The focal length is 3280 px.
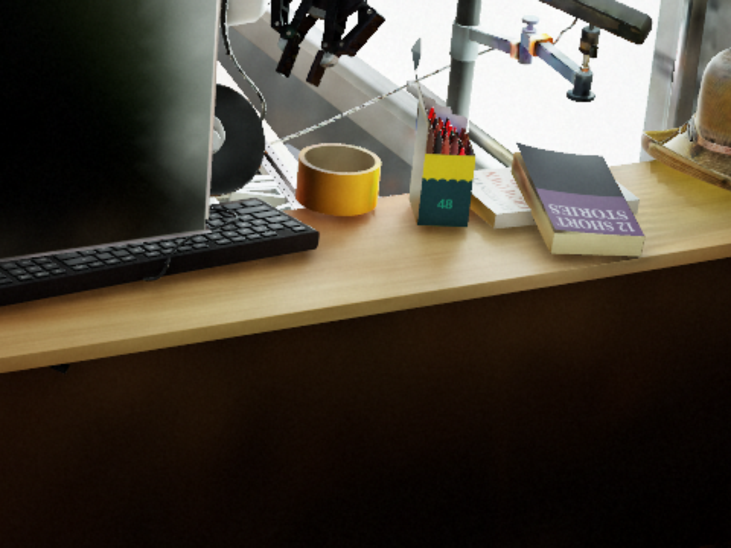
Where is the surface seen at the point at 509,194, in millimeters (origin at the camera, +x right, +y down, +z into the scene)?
(158, -88, 3614)

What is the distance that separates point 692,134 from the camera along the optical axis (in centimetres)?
381.4

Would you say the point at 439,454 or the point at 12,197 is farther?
the point at 439,454

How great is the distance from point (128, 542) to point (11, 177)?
0.51m

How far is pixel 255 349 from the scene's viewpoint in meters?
3.39

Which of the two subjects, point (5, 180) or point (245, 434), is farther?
point (245, 434)

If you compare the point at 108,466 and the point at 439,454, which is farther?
the point at 439,454

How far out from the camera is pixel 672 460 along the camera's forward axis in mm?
3755

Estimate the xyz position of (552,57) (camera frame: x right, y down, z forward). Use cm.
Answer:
(24.1, -28.0, 424.2)

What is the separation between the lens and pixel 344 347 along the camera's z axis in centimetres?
344.9

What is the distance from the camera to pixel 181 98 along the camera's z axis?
313.8cm

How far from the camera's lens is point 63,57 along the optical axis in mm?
3057

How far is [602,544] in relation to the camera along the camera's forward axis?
12.320ft

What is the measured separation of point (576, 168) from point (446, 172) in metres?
0.17

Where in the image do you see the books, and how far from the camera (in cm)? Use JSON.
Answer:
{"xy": [558, 183], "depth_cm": 358.8}

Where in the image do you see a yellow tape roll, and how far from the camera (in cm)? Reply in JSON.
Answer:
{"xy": [326, 187], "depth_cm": 354.9}

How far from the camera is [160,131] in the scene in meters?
3.14

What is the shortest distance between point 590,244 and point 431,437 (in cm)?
27.2

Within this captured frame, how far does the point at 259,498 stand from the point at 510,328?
0.33 meters
